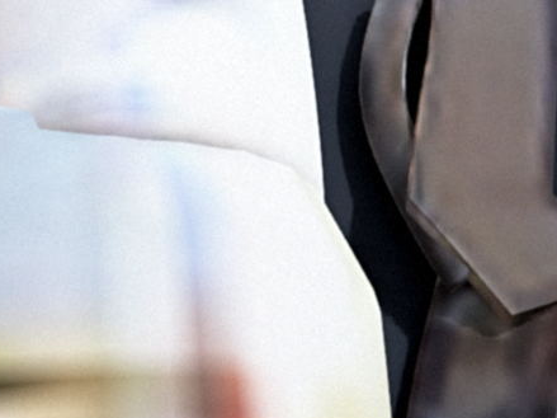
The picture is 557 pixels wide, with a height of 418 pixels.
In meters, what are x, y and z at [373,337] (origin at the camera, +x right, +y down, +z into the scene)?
(0.005, 0.007, 0.079)

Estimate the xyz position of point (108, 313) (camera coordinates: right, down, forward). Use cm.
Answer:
(-0.8, 0.5, 7.2)

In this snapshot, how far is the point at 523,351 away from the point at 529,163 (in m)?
0.015

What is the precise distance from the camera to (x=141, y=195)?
7.6cm

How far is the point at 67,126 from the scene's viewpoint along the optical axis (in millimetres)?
80

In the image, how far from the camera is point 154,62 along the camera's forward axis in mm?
81

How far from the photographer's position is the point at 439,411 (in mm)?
110

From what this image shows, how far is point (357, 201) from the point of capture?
121mm

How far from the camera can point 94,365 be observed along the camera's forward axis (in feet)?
0.231

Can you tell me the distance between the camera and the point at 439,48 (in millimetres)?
124

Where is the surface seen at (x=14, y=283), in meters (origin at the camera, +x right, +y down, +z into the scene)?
(-0.013, 0.004, 0.072)

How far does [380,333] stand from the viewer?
0.266 ft

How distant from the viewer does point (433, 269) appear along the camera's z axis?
0.388 ft
